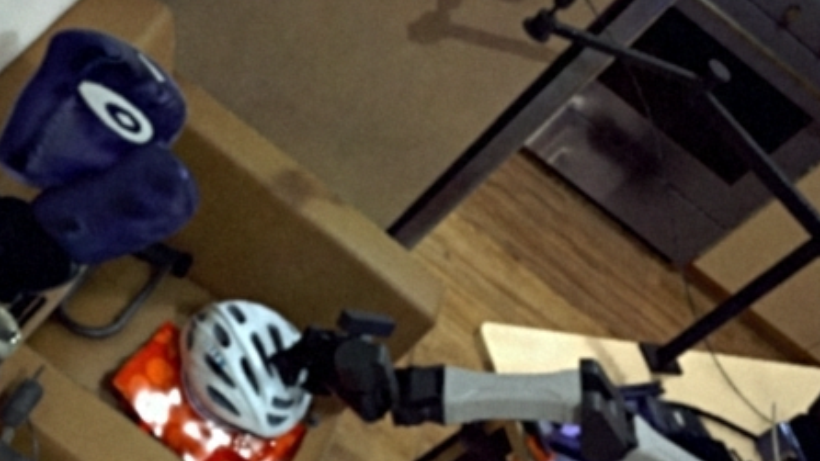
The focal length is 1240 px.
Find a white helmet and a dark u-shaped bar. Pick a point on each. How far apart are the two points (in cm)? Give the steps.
White helmet: at (247, 340), depth: about 188.3 cm
Dark u-shaped bar: at (155, 254), depth: about 210.0 cm
Offset across the image: about 20.2 cm
Depth offset = 210.0 - 188.3 = 21.7 cm
Distance = sqrt(offset across the image^2 + depth offset^2) = sqrt(20.2^2 + 21.7^2) = 29.6 cm
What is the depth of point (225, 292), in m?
2.154
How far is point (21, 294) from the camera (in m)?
1.383
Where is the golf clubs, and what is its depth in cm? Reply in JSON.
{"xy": [57, 127], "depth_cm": 133.0}
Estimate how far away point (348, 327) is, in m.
1.730
